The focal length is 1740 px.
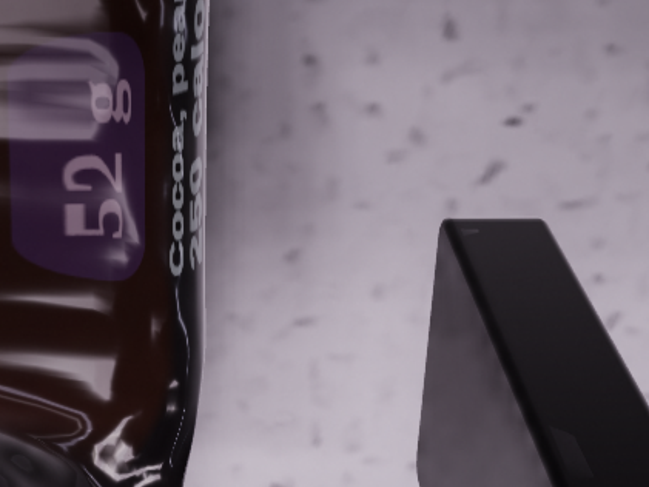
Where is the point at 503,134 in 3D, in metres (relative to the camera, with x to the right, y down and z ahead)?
(0.020, -0.012, 0.202)

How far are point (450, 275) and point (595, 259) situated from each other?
9.7 cm

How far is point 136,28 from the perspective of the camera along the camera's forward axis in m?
0.17

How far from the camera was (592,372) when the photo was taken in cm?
10.0

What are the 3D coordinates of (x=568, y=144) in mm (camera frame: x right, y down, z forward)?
(27, -11, 203)

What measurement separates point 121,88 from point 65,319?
0.087ft

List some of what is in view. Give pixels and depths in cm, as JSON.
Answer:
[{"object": "small candy bar", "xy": [13, 318], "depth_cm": 18.2}]

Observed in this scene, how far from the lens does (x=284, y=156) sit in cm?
20.0

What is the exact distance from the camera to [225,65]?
0.20 meters

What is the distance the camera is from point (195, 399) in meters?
0.19

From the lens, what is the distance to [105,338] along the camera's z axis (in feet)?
0.60

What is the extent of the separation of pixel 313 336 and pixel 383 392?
0.01 metres

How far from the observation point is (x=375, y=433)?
0.22m

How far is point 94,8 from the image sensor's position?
6.61 inches
